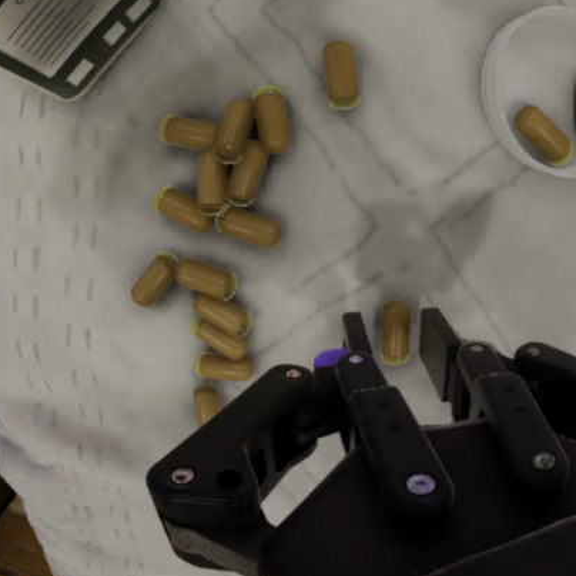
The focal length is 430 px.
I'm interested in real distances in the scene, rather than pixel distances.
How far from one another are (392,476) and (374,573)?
0.061ft

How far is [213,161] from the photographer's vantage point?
6.38 inches

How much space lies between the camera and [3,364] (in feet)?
0.658

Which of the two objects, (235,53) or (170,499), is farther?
(235,53)

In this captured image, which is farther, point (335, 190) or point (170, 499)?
point (335, 190)

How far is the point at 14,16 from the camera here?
3.76 inches

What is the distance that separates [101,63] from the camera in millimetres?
154

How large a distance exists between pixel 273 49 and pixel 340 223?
0.253 ft

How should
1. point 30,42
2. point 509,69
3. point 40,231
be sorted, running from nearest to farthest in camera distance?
1. point 30,42
2. point 509,69
3. point 40,231

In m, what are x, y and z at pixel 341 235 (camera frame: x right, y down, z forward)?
(0.022, -0.021, 0.171)

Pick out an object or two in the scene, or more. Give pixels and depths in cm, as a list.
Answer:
- capsule (274, 137): 15.8 cm

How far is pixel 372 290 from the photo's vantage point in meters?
0.177

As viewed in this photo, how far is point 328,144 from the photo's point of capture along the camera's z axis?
0.539 feet

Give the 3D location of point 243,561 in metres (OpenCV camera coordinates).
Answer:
(-0.009, 0.053, 0.071)

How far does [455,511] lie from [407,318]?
0.351 feet

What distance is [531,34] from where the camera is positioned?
0.124 meters

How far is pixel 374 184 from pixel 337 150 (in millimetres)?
20

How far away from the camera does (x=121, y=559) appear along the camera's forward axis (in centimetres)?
26.6
